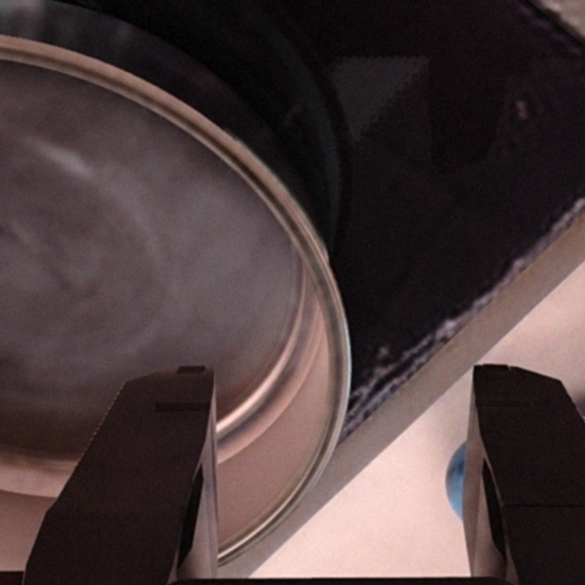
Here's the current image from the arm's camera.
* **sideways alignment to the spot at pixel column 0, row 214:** Left 2.1 inches.
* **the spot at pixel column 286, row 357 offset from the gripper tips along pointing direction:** 1.7 inches.
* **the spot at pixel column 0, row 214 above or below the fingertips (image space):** Above.
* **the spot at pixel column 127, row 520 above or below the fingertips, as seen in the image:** Below.
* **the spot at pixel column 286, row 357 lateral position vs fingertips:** Left 0.4 inches.
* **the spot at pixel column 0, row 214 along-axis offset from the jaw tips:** 1.8 inches.
